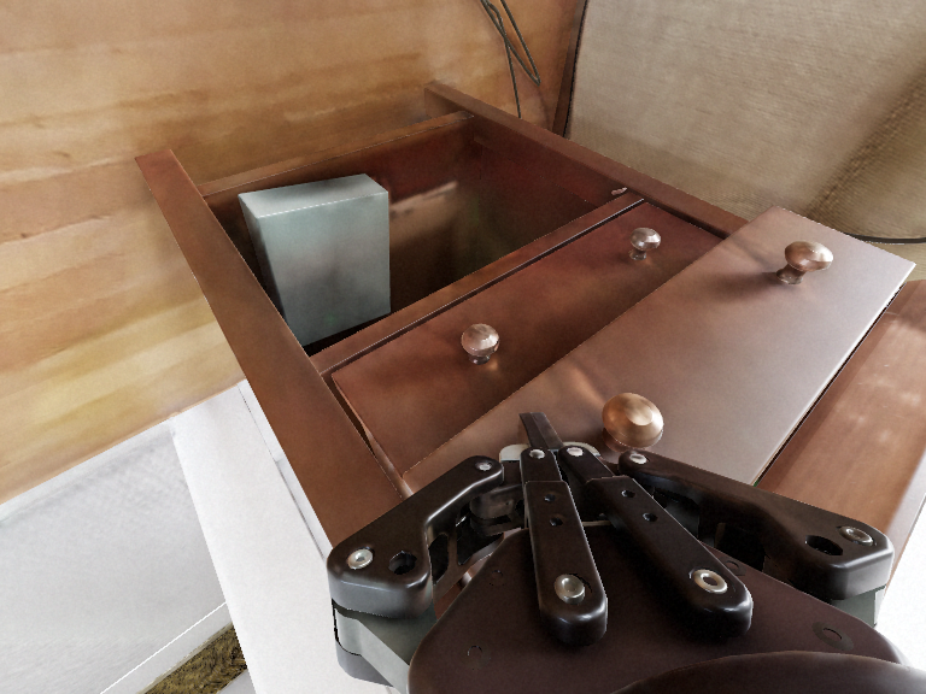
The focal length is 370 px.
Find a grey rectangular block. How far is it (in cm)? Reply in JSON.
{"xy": [305, 256], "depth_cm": 43.8}
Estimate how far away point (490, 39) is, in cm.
62.6
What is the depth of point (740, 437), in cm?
17.5
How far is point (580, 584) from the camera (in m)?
0.065
